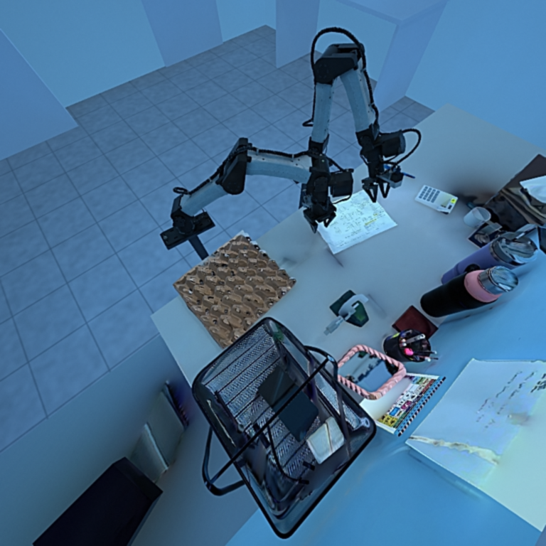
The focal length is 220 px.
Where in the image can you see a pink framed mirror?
(360, 367)

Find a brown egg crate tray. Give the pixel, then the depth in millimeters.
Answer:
(260, 284), 801 millimeters

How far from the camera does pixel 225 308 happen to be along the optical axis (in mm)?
754

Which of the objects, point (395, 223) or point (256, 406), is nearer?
point (256, 406)

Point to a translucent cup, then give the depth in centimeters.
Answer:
(480, 217), 88.3 centimeters

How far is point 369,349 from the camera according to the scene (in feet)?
2.146

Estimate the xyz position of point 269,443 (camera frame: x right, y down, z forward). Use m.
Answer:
(-0.007, 0.369, 0.476)

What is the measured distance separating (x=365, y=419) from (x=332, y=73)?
92.4 cm

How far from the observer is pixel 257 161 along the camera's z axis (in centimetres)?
58.0

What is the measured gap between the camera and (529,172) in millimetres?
852

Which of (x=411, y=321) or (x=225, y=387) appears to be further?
(x=411, y=321)

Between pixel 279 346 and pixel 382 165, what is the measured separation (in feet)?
2.509

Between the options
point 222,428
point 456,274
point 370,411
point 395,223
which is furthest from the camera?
point 395,223

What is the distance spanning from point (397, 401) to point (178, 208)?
831 mm

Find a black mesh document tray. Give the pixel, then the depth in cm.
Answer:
(232,380), 53.3 cm

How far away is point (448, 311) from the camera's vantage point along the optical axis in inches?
26.23

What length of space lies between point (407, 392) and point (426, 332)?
0.270 m

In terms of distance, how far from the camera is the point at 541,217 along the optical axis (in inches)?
29.62

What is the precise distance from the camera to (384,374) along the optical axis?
0.564m

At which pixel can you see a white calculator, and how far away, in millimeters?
[444, 202], 911 millimeters

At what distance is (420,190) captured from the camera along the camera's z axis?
37.38 inches

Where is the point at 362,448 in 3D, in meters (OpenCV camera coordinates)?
(0.177, 0.347, 0.436)
